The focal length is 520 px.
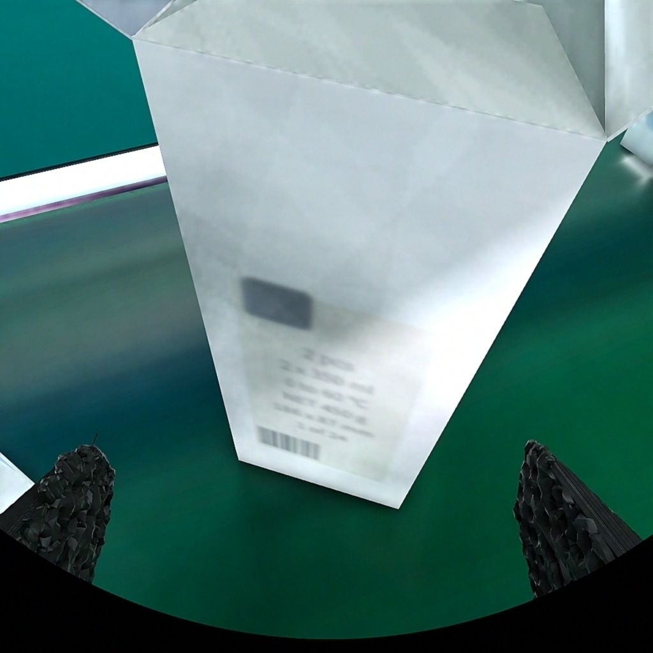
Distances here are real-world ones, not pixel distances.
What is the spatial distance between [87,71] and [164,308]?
0.949ft

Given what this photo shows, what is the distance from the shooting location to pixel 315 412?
0.203m

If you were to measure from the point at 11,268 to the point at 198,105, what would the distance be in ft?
1.014

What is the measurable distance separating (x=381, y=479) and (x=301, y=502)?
0.165 ft

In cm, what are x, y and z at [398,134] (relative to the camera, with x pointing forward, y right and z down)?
(9.7, 1.3, -3.6)

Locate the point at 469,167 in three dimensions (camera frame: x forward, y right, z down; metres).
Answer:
(0.098, 0.027, -0.030)

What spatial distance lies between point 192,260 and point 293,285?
30 millimetres

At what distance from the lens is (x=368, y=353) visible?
0.159m

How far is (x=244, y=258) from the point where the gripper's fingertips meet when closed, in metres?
0.057

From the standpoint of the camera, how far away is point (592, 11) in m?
0.114

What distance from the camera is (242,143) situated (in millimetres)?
110

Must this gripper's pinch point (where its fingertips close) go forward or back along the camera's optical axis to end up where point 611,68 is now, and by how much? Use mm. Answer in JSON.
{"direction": "back", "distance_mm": 20}

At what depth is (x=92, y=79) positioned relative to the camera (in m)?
0.473

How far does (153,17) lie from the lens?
10.2 centimetres

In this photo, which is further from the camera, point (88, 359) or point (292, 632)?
point (88, 359)

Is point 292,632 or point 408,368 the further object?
point 292,632

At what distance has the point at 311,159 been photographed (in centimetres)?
10.8

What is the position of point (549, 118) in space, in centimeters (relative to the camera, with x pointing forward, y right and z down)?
(8.9, 3.8, -3.5)

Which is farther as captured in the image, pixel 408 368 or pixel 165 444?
pixel 165 444

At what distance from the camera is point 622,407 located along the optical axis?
296 mm

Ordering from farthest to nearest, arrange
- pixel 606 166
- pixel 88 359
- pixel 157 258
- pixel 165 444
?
1. pixel 606 166
2. pixel 157 258
3. pixel 88 359
4. pixel 165 444

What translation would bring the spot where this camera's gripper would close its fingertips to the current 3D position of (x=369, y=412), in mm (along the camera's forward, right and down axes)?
(73, 19, 1)

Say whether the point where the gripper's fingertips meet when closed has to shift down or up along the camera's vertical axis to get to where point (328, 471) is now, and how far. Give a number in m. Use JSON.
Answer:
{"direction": "down", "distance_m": 0.039}

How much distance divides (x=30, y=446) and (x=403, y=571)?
20.5 cm

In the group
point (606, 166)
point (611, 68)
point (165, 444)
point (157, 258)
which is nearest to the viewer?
point (611, 68)

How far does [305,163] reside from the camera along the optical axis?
0.109 m

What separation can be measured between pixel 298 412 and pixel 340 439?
2.3cm
